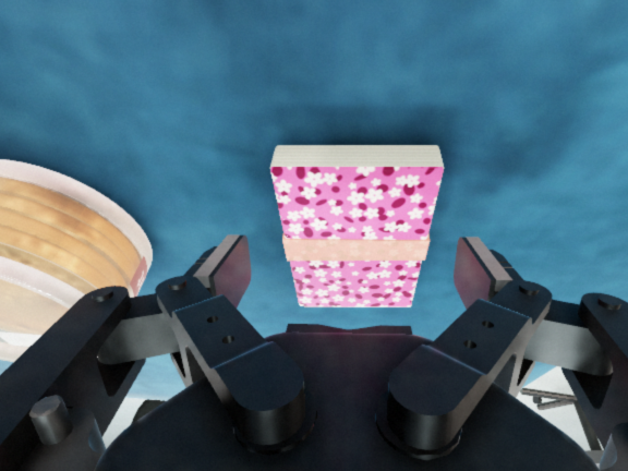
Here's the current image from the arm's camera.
[request] What's farther from the viewpoint: the pink patterned box at pixel 325,192 or the spot at 322,372? Tell me briefly.
[reply] That's the pink patterned box at pixel 325,192.
[request] The spot at 524,39 vs the spot at 279,372: is the first one farther from the camera? Yes or no?
[reply] Yes.
[request] Give me the depth of the spot at 387,20. Measure in inches. Tell me briefly.
[reply] The spot at 387,20 sits about 3.9in away.
[request] From the camera's point of view, is the spot at 297,168 more than 2in away? Yes or no?
[reply] Yes.
[request] What depth would a depth sensor at the camera report for the spot at 51,116, in inches? Tell me briefly.
[reply] Roughly 5.3in from the viewpoint.
[request] What's the spatial distance between the spot at 51,116 and the pink patterned box at pixel 325,192, in inches? Tell me briefly.
[reply] About 3.9in.
